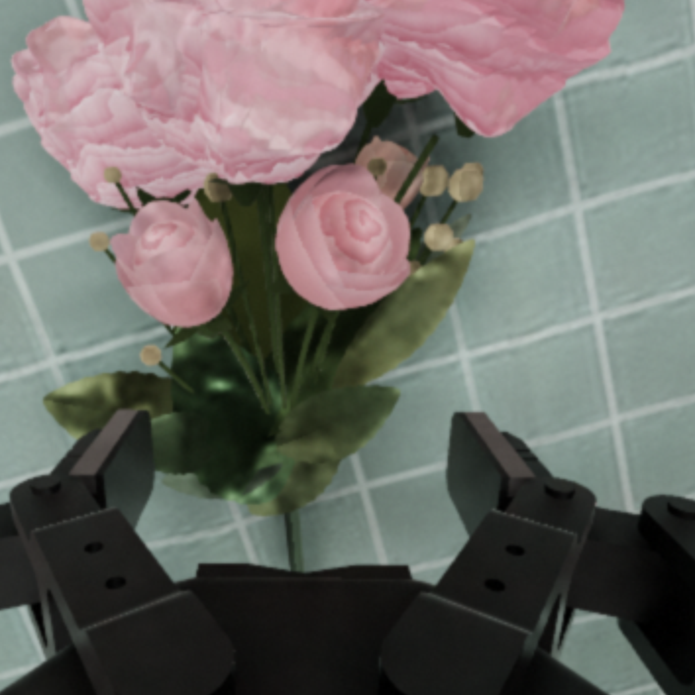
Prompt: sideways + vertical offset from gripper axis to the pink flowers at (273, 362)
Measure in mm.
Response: 8mm to the left, 11mm up.

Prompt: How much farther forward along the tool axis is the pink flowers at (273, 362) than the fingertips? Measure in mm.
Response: ~34mm.

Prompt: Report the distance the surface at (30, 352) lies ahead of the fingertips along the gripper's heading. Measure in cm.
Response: ~7.4cm.

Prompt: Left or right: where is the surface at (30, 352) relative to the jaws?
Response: Left.

